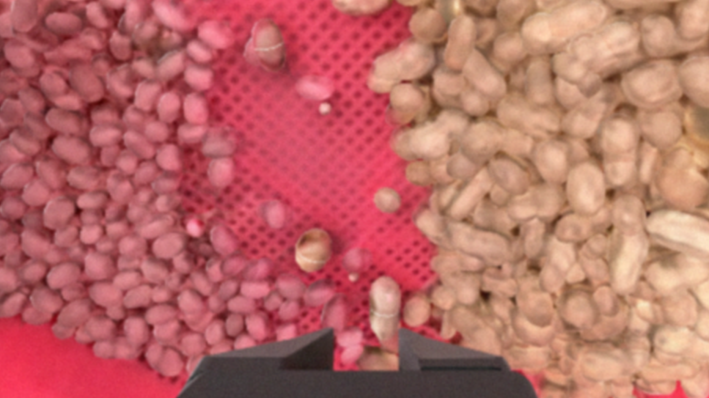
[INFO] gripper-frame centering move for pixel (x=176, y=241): left by 84 millimeters / up by 17 millimeters
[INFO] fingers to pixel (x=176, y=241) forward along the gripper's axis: 59 millimeters
